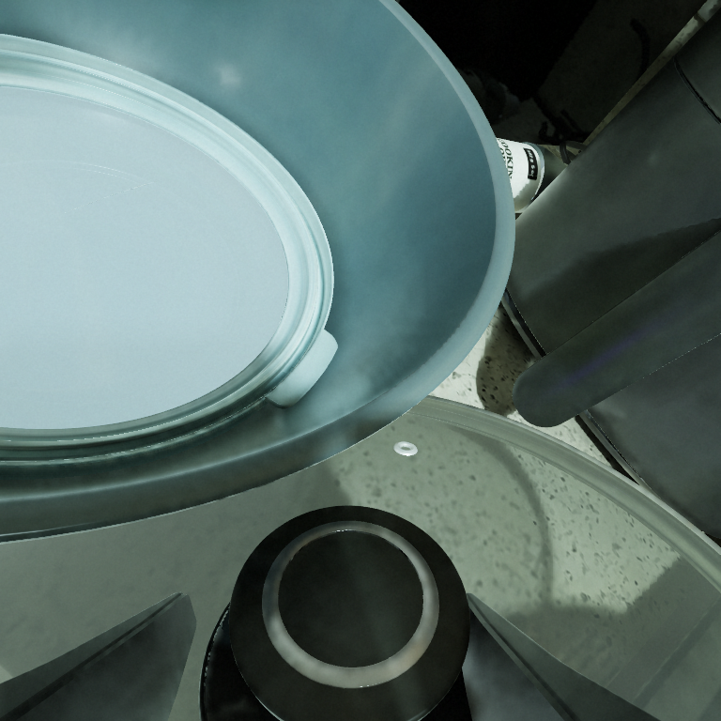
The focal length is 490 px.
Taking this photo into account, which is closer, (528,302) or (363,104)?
(363,104)

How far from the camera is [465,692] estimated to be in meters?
0.099

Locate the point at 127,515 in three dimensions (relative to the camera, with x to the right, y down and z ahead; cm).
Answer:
(-3.6, 2.4, 7.6)

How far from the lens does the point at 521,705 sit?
68mm

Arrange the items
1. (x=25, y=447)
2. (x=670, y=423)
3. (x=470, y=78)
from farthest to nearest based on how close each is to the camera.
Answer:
(x=470, y=78) → (x=670, y=423) → (x=25, y=447)

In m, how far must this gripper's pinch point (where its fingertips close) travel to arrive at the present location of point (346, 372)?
0.089

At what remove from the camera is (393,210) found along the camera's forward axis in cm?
23.0

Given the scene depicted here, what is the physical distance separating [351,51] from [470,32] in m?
0.119

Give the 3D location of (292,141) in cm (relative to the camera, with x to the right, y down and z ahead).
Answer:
(-3.7, -11.9, 26.6)

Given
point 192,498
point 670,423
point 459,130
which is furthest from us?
point 670,423

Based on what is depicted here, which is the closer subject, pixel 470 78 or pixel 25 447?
pixel 25 447

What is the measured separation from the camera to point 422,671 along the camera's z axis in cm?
8.3

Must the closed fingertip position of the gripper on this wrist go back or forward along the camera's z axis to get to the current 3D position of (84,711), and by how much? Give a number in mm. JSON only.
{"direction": "back", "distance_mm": 40}

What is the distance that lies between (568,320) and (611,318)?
0.082m

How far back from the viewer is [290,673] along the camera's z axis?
0.081 meters

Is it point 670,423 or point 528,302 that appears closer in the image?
point 670,423

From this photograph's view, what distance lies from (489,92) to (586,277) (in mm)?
179

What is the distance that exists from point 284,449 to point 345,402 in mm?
57

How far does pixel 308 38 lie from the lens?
248 millimetres

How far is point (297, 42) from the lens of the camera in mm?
251

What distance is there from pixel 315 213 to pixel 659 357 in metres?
0.172

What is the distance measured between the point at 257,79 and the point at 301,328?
15.0 cm

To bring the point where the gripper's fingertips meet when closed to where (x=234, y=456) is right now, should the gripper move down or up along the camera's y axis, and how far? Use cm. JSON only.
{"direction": "up", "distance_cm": 2.6}

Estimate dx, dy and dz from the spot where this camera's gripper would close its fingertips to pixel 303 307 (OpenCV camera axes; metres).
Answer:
(-0.018, -0.078, 0.113)

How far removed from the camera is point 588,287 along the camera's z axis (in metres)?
0.284

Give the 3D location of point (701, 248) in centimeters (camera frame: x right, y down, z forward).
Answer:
(13.4, -4.4, 19.2)

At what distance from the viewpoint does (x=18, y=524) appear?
0.069 meters
